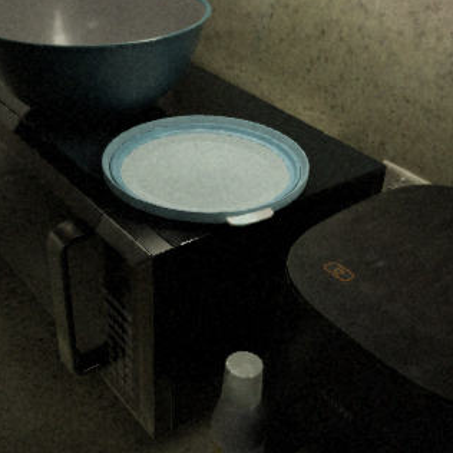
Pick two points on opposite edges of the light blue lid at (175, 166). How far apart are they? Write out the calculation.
Actual size ≈ 22.1 cm
Edges: (102, 161), (307, 177)
Apparent size = sqrt((307 - 102)^2 + (177 - 161)^2) = 206 px
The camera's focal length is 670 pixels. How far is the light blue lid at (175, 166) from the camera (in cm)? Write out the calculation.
Distance = focal length * actual size / apparent size = 670 * 22.1 / 206 = 71.9 cm
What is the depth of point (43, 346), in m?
0.894
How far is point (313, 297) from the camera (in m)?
0.541
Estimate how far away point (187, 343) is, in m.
0.695
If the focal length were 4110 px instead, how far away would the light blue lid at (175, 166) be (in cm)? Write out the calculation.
Distance = focal length * actual size / apparent size = 4110 * 22.1 / 206 = 440.9 cm
